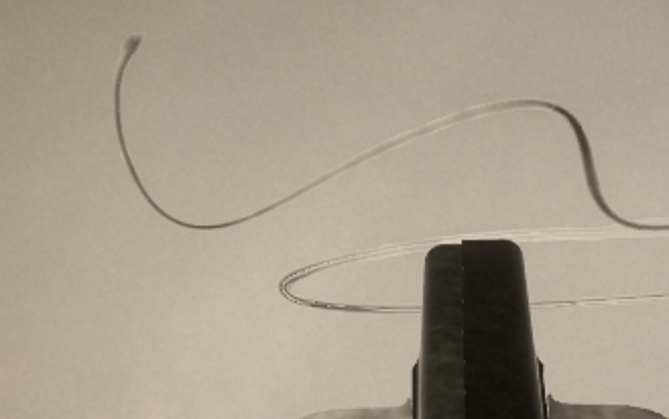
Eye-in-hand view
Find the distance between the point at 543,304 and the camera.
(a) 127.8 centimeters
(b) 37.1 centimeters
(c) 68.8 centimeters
(b)
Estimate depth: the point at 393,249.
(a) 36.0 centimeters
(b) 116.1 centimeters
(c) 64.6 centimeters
(a)
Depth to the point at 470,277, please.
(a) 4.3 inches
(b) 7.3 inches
(a)
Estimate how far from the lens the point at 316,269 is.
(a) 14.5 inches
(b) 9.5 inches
(a)
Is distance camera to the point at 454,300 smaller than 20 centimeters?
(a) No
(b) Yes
(b)
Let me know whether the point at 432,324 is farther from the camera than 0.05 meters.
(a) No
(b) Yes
(b)
